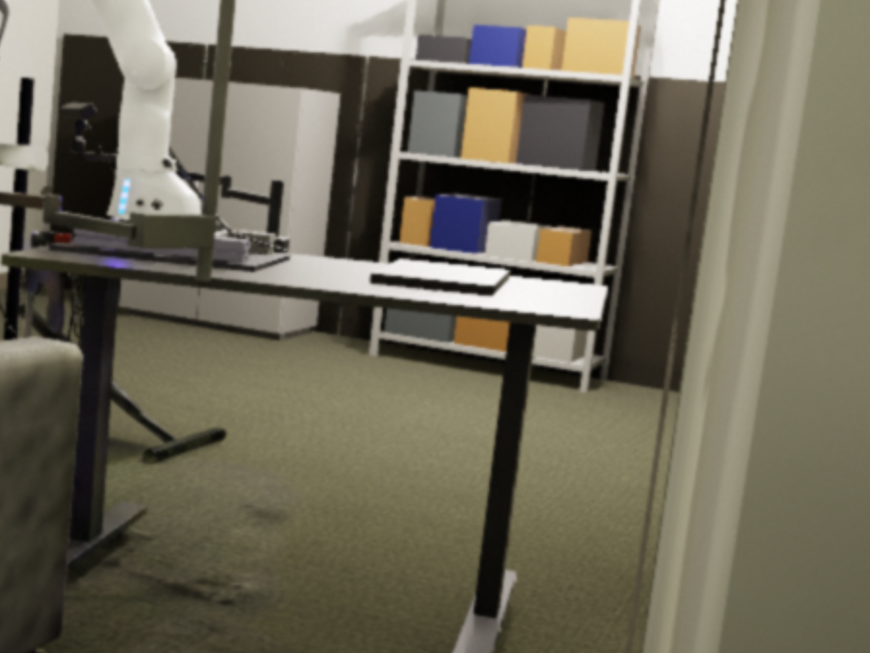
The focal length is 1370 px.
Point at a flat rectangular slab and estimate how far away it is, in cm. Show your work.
Position in the image: (468, 280)
Opposite edges: (374, 270), (504, 283)
Apparent size = √((504 - 374)² + (283 - 270)²) = 131 px
Actual size ≈ 26.7 cm
Depth = focal length · actual size / apparent size = 1370 · 26.7 / 131 = 279.2 cm
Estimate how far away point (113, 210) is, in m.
2.979
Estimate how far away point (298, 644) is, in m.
2.829
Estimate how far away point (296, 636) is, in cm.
287.1
